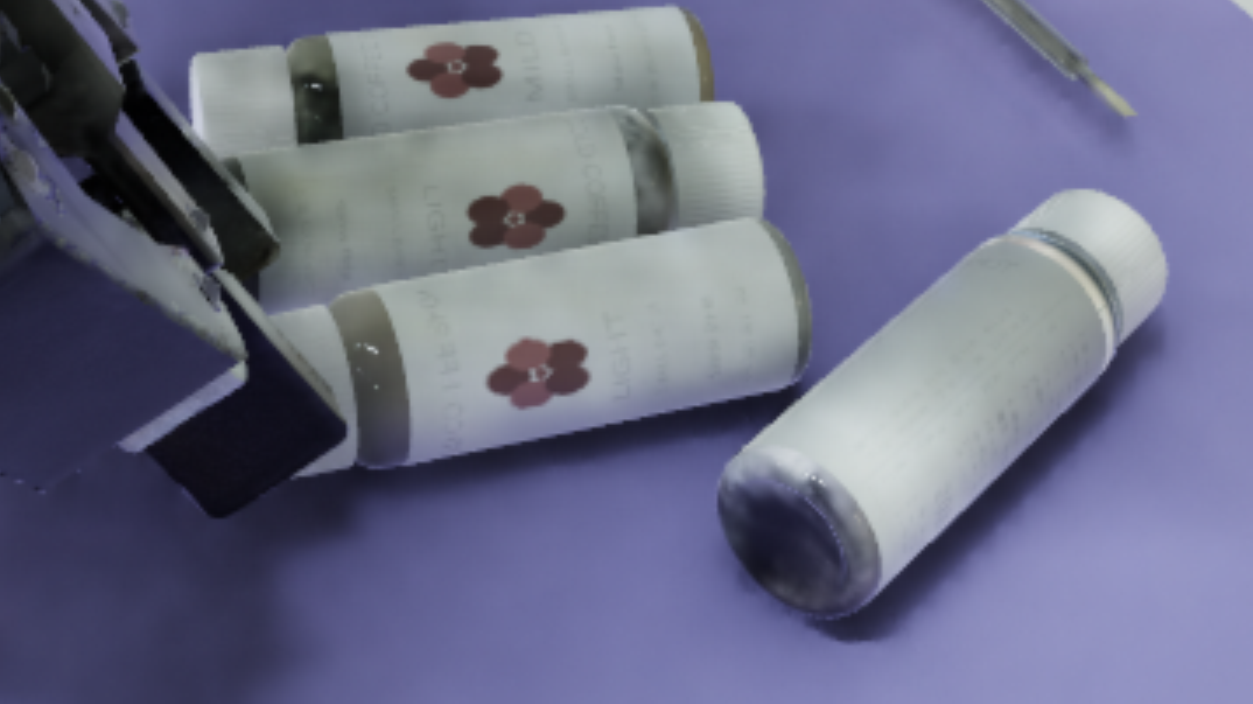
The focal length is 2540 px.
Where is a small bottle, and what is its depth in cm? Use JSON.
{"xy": [446, 355], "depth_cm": 32.8}
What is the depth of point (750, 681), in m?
0.312
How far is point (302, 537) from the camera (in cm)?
33.0
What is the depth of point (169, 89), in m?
0.410
